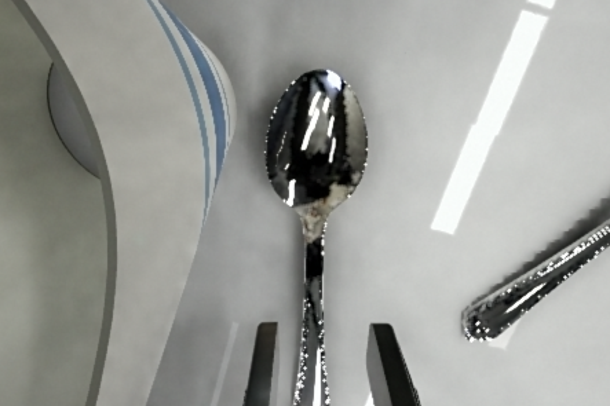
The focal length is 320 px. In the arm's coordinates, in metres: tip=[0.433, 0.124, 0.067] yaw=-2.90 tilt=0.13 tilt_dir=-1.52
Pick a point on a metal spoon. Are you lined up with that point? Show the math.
Metal spoon: pixel (324, 178)
Where the gripper would land: (319, 296)
Gap right in the picture ≈ 0.001 m
Gap up in the picture ≈ 0.047 m
Picture right, in the arm's axes = (cos(yaw), sin(yaw)) = (cos(-2.90), sin(-2.90)) = (-0.971, -0.239)
Picture up, in the arm's axes = (-sin(yaw), cos(yaw)) = (0.239, -0.971)
Move = gap right · picture right + gap up · picture up = 0.001 · (-0.971, -0.239) + 0.047 · (0.239, -0.971) = (0.010, -0.046) m
Goal = tip + move = (0.433, 0.124) + (0.010, -0.046) = (0.443, 0.078) m
Length of the move = √(0.010² + (-0.046)²) = 0.047 m
Lined up (within 0.02 m)? 0.047 ≥ 0.02, so no
